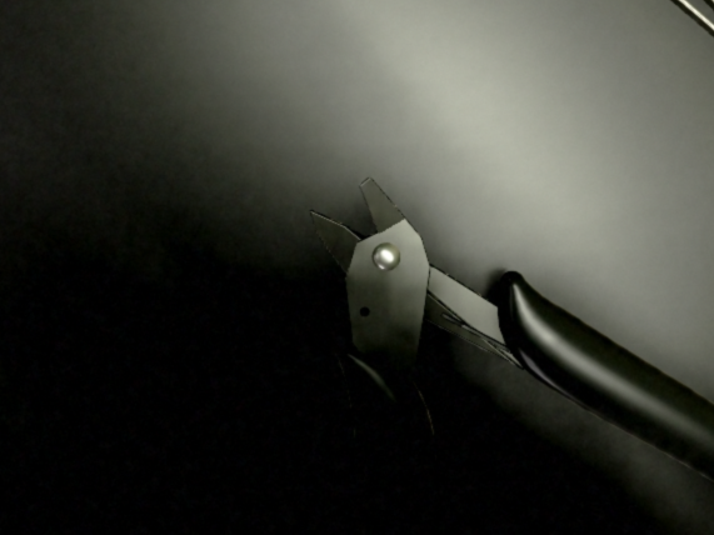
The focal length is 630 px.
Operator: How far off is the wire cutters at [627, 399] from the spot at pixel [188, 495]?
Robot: 3.1 in
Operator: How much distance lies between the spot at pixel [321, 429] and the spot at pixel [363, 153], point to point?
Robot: 2.0 in
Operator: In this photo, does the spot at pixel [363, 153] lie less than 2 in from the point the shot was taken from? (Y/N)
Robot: N
